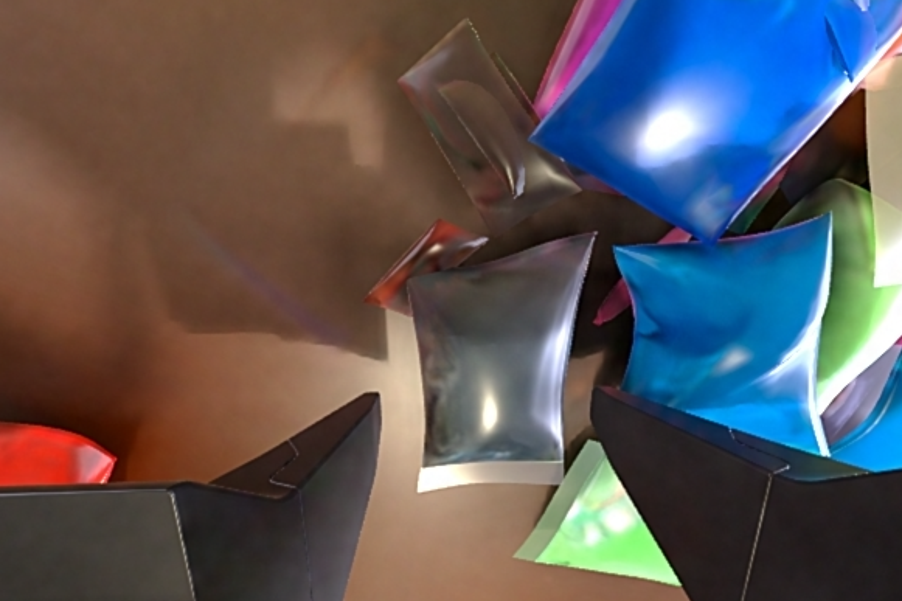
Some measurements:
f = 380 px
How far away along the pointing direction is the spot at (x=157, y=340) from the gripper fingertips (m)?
Close to 0.021m.

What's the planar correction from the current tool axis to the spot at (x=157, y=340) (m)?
Adjust 0.103m to the left and 0.014m up.

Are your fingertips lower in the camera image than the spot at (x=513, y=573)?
No.

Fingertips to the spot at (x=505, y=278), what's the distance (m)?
The gap is 0.036m.

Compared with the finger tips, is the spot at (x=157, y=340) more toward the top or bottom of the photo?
The spot at (x=157, y=340) is closer to the top edge than the finger tips.

